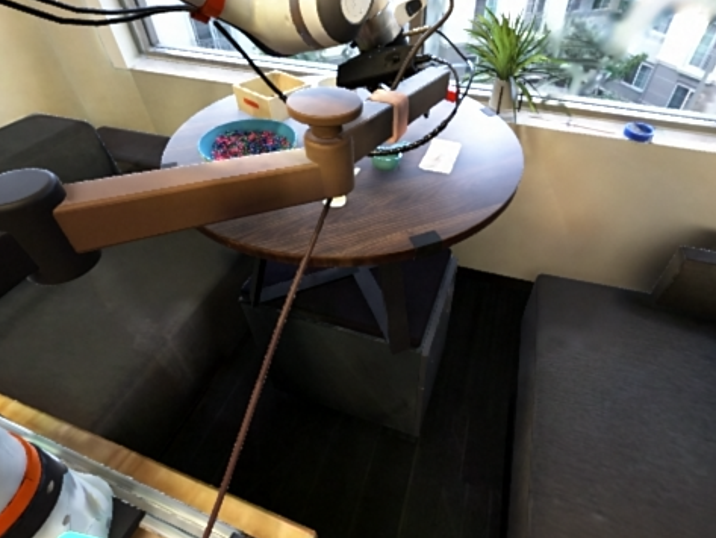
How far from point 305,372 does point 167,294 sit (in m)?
0.531

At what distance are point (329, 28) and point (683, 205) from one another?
4.823 ft

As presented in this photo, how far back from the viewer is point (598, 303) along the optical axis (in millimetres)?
1349

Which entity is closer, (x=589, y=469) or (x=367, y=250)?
(x=367, y=250)

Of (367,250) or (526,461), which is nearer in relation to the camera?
(367,250)

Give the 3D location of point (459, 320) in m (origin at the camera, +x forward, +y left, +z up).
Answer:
(1.801, -0.475, -0.224)

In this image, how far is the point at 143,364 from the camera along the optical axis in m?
1.290

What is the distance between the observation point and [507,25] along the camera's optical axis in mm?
1191

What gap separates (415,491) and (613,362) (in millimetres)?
755

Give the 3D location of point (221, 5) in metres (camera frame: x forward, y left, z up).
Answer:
(0.500, 0.161, 0.325)

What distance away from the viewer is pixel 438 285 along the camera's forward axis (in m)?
1.139

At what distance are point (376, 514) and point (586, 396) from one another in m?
0.743

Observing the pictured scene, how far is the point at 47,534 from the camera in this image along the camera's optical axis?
1.595 ft

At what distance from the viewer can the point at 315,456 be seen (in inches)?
57.76

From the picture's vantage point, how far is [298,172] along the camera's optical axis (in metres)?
0.244

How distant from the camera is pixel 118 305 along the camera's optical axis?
4.700 feet

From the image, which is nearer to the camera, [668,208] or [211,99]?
[668,208]
